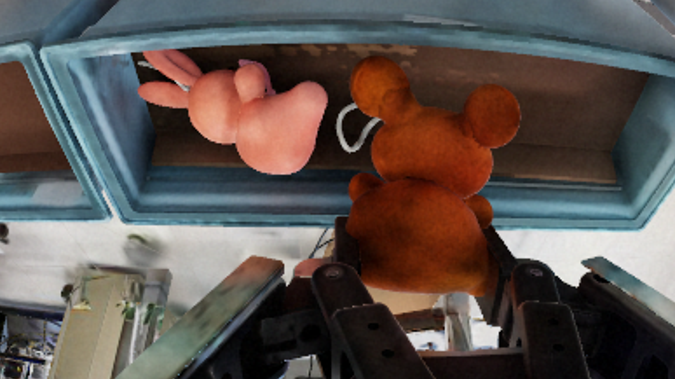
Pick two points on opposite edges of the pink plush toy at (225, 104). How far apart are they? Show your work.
Real span ≈ 3.6 cm
Edges: (213, 141), (241, 59)
Span in the image = √((241 - 213)² + (141 - 59)²) = 87 px
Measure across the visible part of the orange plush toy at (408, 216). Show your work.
Real span ≈ 5.7 cm
Edges: (394, 291), (431, 106)
Span in the image = √((431 - 394)² + (291 - 106)²) = 189 px
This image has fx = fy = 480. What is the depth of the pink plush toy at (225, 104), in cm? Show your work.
Depth = focal length · real span / span in the image = 480 · 3.6 / 87 = 19.9 cm
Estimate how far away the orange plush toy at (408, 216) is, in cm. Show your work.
Depth = focal length · real span / span in the image = 480 · 5.7 / 189 = 14.5 cm
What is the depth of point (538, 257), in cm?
157.4
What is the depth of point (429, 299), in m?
1.466
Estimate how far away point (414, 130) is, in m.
0.141
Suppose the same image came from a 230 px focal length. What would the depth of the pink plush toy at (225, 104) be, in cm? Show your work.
Depth = focal length · real span / span in the image = 230 · 3.6 / 87 = 9.5 cm
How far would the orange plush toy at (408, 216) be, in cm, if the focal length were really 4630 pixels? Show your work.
Depth = focal length · real span / span in the image = 4630 · 5.7 / 189 = 139.6 cm
